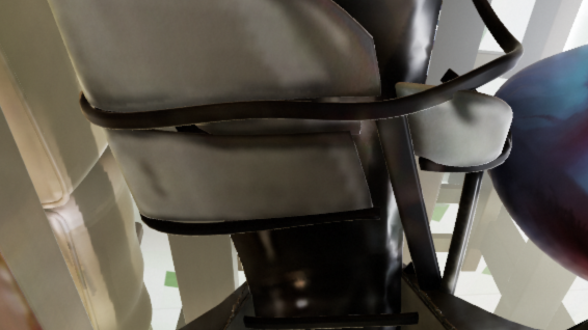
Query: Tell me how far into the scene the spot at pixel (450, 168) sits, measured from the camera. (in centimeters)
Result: Close to 8.5 cm.
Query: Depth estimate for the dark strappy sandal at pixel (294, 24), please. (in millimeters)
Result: Depth: 76 mm.
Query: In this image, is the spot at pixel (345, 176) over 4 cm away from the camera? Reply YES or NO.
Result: YES
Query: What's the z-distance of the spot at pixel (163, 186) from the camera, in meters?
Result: Approximately 0.094 m.
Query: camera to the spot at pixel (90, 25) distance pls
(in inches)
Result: It's 3.3 in away.
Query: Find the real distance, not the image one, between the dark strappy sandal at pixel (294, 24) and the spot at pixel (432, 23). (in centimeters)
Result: I get 3.8 cm.
